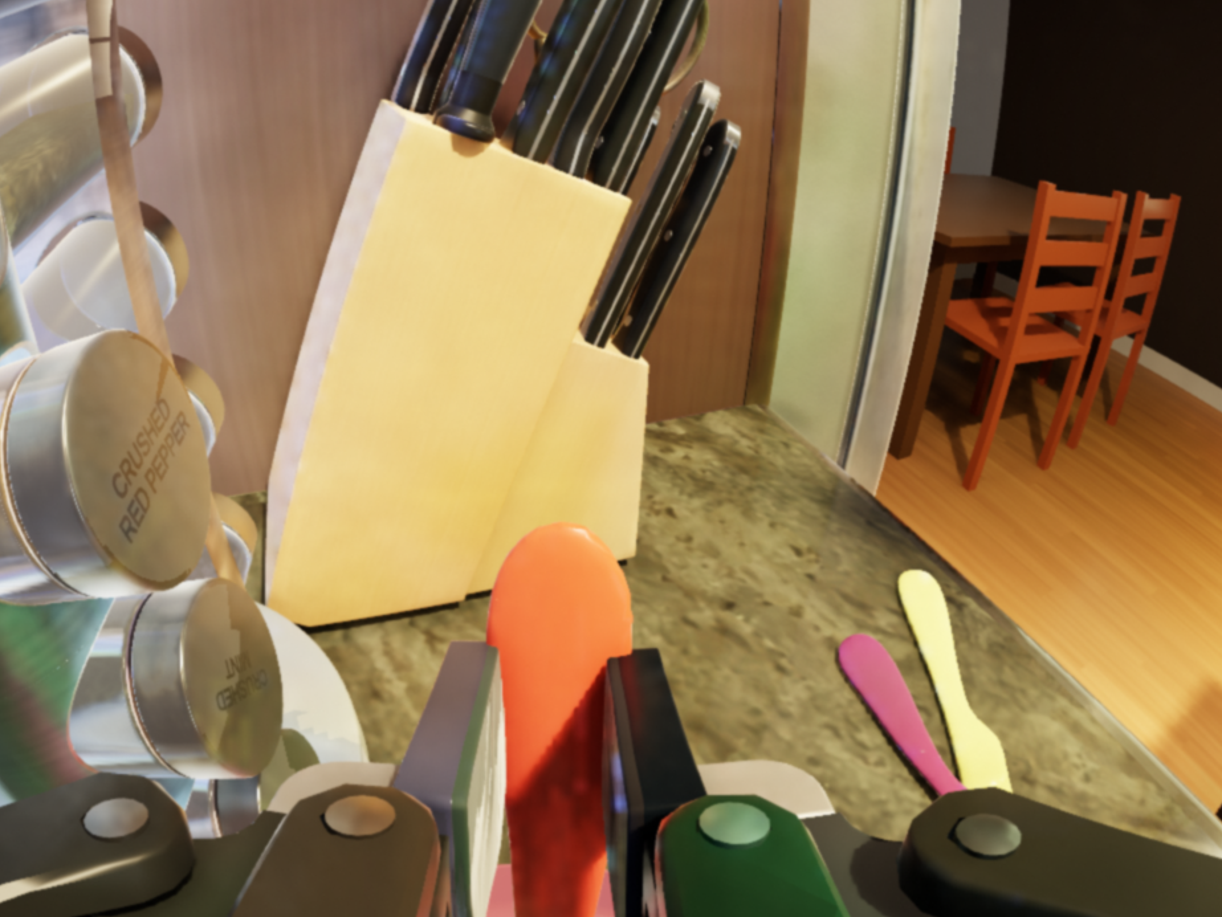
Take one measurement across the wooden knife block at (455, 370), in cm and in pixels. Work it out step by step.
Actual size ≈ 15.3 cm
Edges: (298, 359), (648, 385)
Size in pixels = √((648 − 298)² + (385 − 359)²) = 351 px
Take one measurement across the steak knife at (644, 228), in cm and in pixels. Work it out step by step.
Actual size ≈ 11.4 cm
Edges: (592, 344), (710, 82)
Size in pixels = √((710 − 592)² + (344 − 82)²) = 287 px
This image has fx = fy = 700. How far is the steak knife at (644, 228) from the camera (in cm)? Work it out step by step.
Distance = focal length × actual size / size in pixels = 700 × 11.4 / 287 = 27.8 cm
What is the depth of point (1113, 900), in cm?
2.7
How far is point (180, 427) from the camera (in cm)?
11.1
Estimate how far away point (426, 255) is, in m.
0.23
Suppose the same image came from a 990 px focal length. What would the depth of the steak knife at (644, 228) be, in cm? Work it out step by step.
Distance = focal length × actual size / size in pixels = 990 × 11.4 / 287 = 39.3 cm
